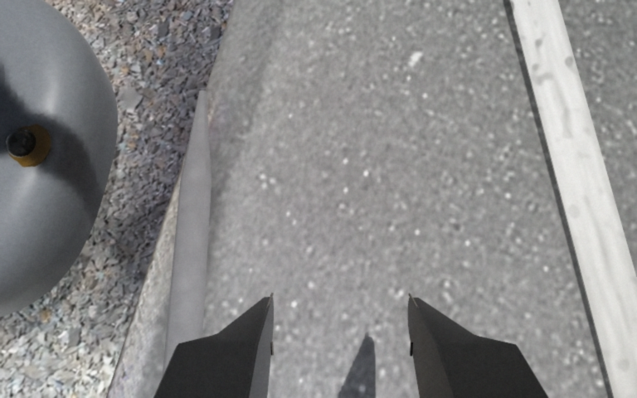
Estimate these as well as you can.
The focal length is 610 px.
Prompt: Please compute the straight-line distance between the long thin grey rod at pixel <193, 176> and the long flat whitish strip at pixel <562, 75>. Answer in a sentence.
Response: The actual distance between the long thin grey rod at pixel <193, 176> and the long flat whitish strip at pixel <562, 75> is close to 10.3 cm.

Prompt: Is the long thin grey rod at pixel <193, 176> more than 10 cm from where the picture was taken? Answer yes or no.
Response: yes

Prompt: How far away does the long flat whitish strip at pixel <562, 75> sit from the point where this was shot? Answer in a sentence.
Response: The depth of the long flat whitish strip at pixel <562, 75> is 16.6 cm.

